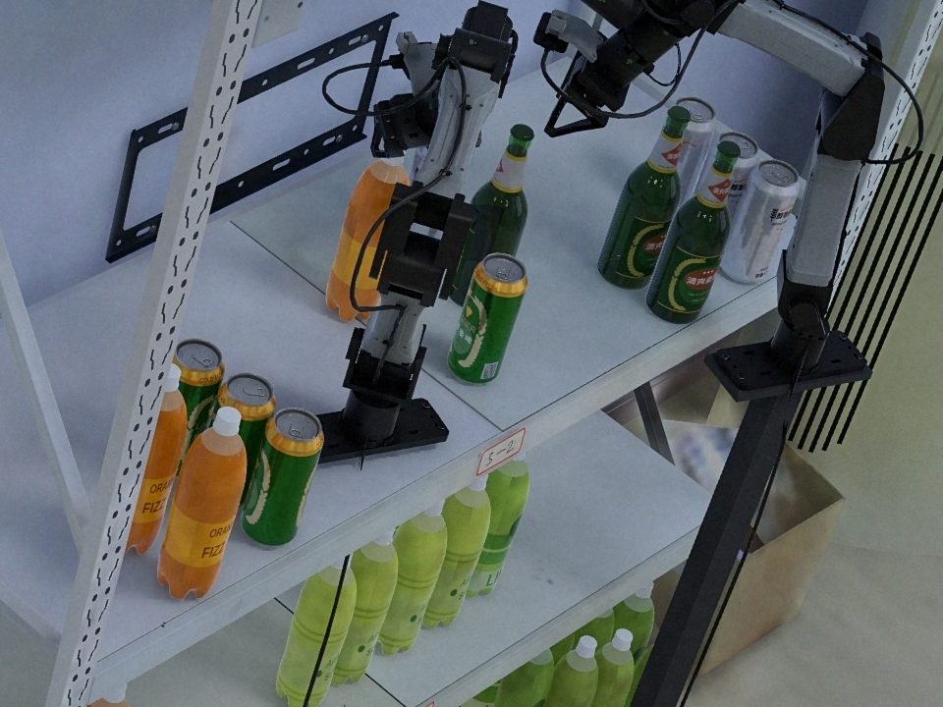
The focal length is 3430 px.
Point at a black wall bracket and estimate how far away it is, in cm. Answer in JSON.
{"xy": [249, 184], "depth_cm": 441.0}
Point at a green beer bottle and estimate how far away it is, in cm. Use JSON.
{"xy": [623, 240], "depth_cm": 436.6}
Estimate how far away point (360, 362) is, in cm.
397.1
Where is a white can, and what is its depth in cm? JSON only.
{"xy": [768, 187], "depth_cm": 438.0}
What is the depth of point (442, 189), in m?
3.701
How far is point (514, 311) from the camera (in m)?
4.123
